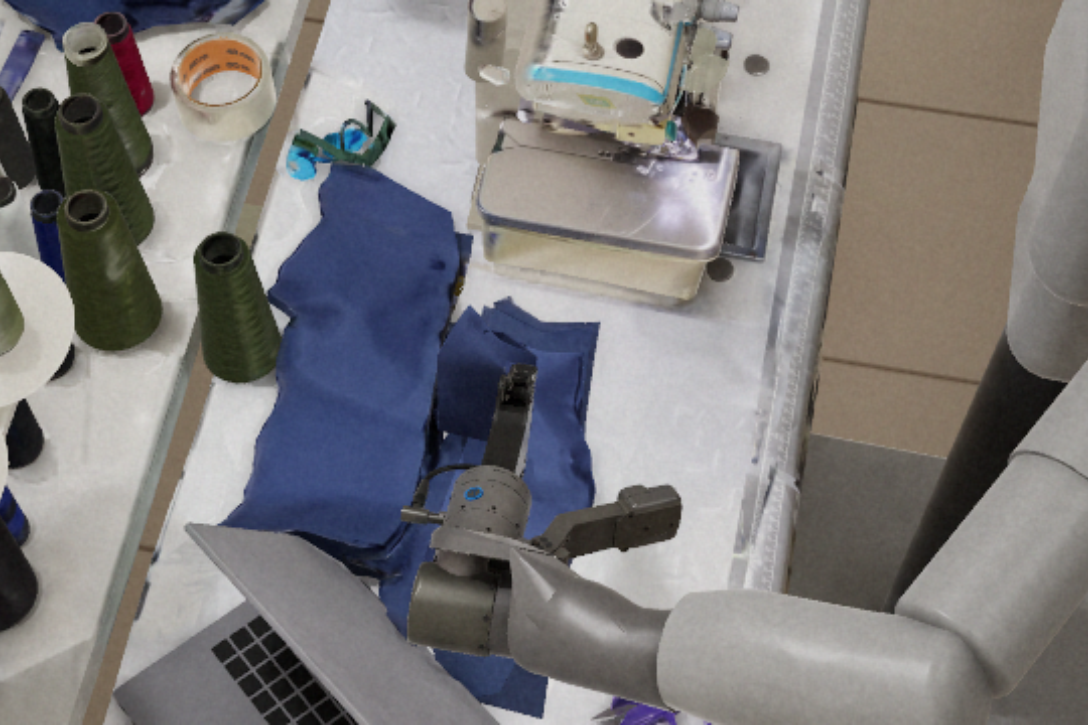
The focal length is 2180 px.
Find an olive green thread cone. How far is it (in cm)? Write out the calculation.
Pixel: (250, 321)
Opposite edges: (197, 310), (269, 303)
Size in pixels = √((269 − 197)² + (310 − 303)²) = 72 px
Real size ≈ 6.1 cm
Depth = focal length × real size / size in pixels = 2180 × 6.1 / 72 = 184.7 cm
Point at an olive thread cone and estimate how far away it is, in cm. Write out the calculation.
Pixel: (121, 309)
Opposite edges: (64, 277), (143, 261)
Size in pixels = √((143 − 64)² + (277 − 261)²) = 81 px
Real size ≈ 6.7 cm
Depth = focal length × real size / size in pixels = 2180 × 6.7 / 81 = 180.3 cm
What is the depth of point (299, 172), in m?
2.023
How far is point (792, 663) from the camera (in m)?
1.282
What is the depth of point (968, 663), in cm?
125.3
